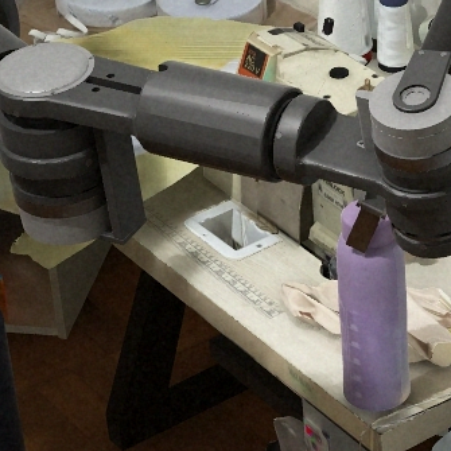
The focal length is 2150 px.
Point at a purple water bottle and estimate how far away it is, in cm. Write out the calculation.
Position in the image: (361, 279)
Opposite edges: (339, 322), (407, 320)
Apparent size = sqrt((407 - 339)**2 + (322 - 320)**2) = 68 px
Real size ~ 7.1 cm
Distance = focal length * real size / apparent size = 2150 * 7.1 / 68 = 224.5 cm
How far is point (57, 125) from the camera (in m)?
1.862
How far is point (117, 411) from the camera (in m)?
3.415
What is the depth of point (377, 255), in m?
2.171
